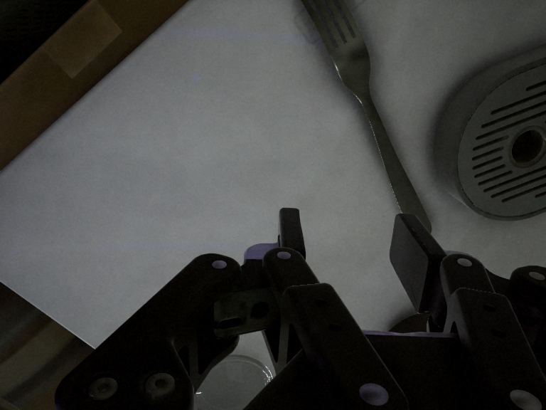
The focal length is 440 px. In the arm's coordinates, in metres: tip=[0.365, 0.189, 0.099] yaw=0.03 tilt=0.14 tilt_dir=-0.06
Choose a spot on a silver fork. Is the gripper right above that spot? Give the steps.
Silver fork: pixel (352, 70)
Where the gripper would land: (286, 143)
Offset right in the image ~ 0.033 m
Offset up in the image ~ 0.049 m
Image right, in the arm's axes = (cos(yaw), sin(yaw)) = (cos(0.03), sin(0.03)) = (1.000, 0.030)
Image up, in the arm's axes = (-sin(yaw), cos(yaw)) = (-0.030, 1.000)
Move = offset right * image right + offset up * image up = 0.033 * (1.000, 0.030) + 0.049 * (-0.030, 1.000) = (0.032, 0.050) m
New position = tip + move = (0.365, 0.189) + (0.032, 0.050) = (0.397, 0.239) m
Length of the move = sqrt(0.032**2 + 0.050**2) = 0.059 m
Lined up (within 0.02 m)? 0.059 >= 0.02, so no
